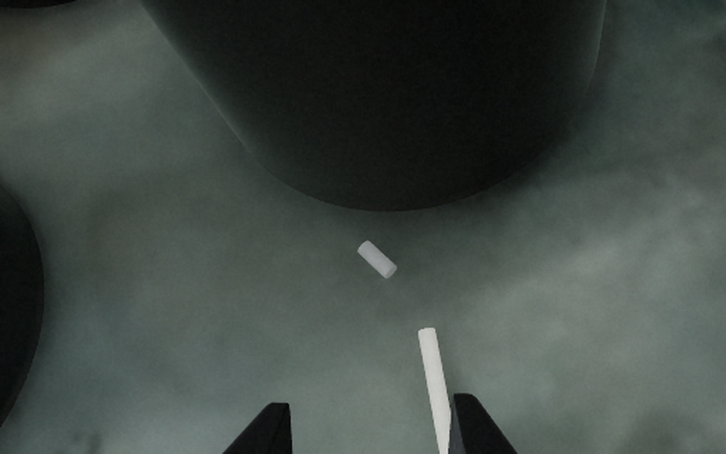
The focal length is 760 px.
**How far back from the lens is the surface at (481,163) (centimetres)? Reply in plain English.**
The distance from the camera to the surface at (481,163) is 15.7 cm.

**Using depth, how far is the surface at (34,237) from the white rod located at (443,426) (centimetres)? Reply in plain English.**
The white rod located at (443,426) lies at a distance from the surface at (34,237) of about 10.9 cm.

**From where this photo was taken, how far away is the white rod located at (443,426) (centimetres)? Reply in plain English.**
Relative to the camera, the white rod located at (443,426) sits at a depth of 15.0 cm.

**Estimate the camera's range to the surface at (536,118). Give it in centimetres. Reply in plain English.**
Looking through the camera, the surface at (536,118) is about 15.4 cm away.

**how far apart the surface at (536,118) and the surface at (29,341)
Give it in centimetres. Reply in plain English.**
Measured in 3D, the distance from the surface at (536,118) to the surface at (29,341) is 12.3 cm.

